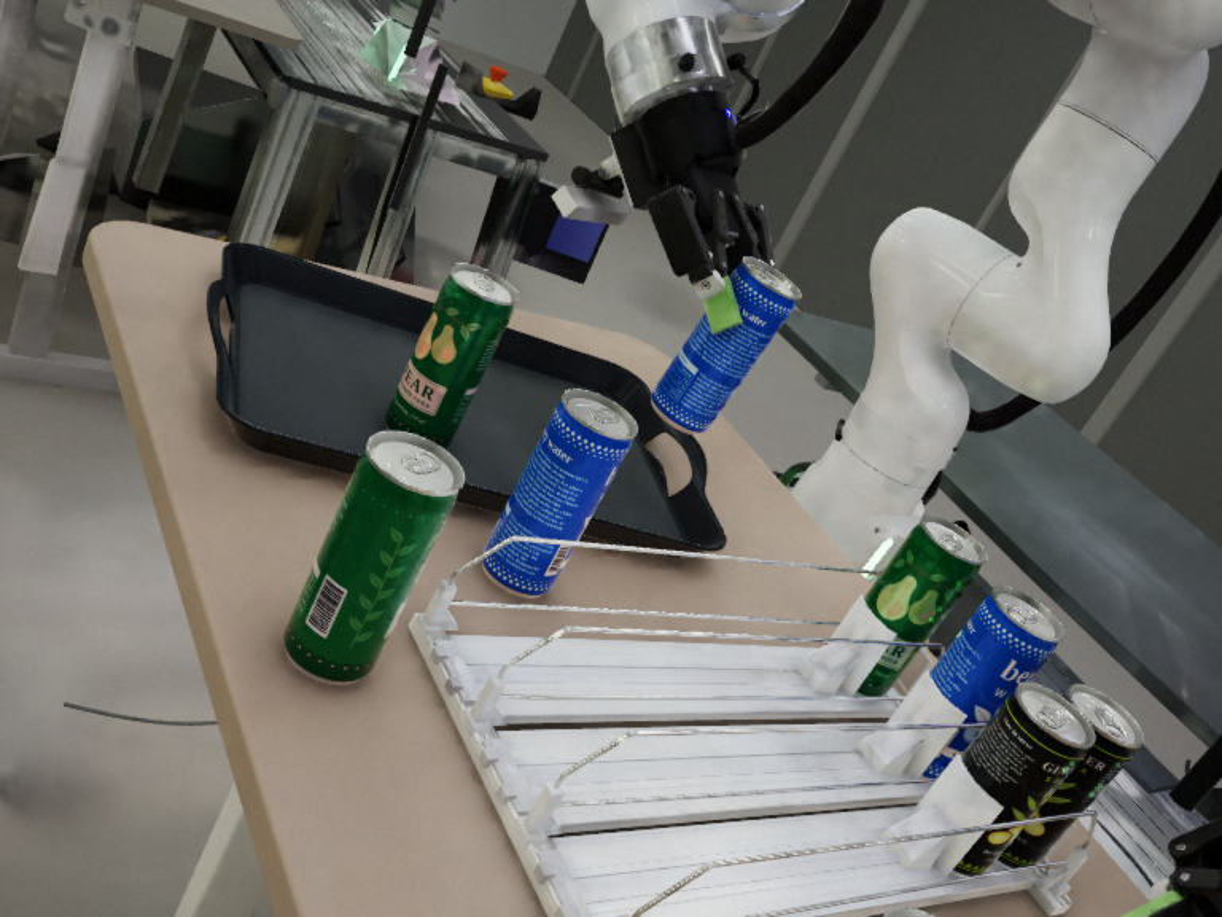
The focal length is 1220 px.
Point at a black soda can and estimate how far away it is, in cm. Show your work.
Pixel: (1033, 763)
Edges: (988, 794), (1067, 701)
Size in pixels = sqrt((1067 - 988)^2 + (794 - 701)^2) = 122 px
Actual size: about 7.6 cm
Distance = focal length * actual size / size in pixels = 1220 * 7.6 / 122 = 76.0 cm
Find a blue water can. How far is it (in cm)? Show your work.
Pixel: (699, 386)
Edges: (668, 424), (777, 270)
Size in pixels = sqrt((777 - 668)^2 + (424 - 270)^2) = 189 px
Actual size: about 14.1 cm
Distance = focal length * actual size / size in pixels = 1220 * 14.1 / 189 = 91.0 cm
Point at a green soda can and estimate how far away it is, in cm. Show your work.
Pixel: (401, 503)
Edges: (313, 678), (426, 439)
Size in pixels = sqrt((426 - 313)^2 + (678 - 439)^2) = 264 px
Actual size: about 13.7 cm
Distance = focal length * actual size / size in pixels = 1220 * 13.7 / 264 = 63.3 cm
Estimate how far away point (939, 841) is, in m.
0.72
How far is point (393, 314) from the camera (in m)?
1.04
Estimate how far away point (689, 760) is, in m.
0.71
